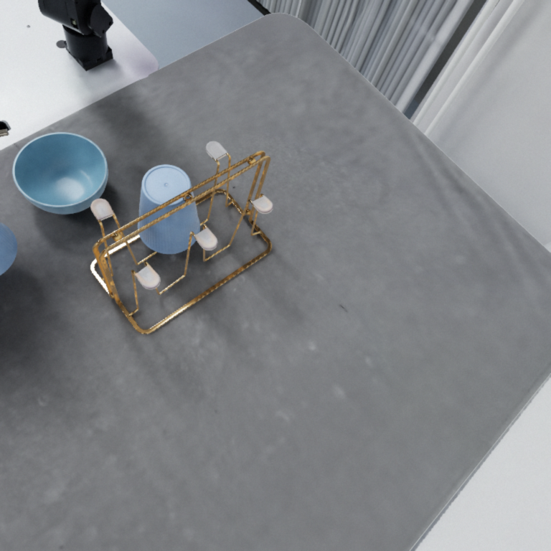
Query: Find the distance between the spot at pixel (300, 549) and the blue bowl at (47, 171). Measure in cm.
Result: 60.9 cm
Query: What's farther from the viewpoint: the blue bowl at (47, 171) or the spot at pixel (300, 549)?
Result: the blue bowl at (47, 171)
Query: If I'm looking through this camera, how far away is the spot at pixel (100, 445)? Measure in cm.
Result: 59.1 cm
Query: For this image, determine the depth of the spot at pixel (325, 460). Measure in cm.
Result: 63.0 cm
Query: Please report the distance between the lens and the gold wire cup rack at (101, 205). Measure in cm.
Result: 55.2 cm
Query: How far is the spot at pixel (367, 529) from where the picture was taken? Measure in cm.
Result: 60.6 cm
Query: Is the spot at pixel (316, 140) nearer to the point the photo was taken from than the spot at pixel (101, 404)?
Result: no
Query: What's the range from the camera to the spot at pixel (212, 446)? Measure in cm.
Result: 61.3 cm
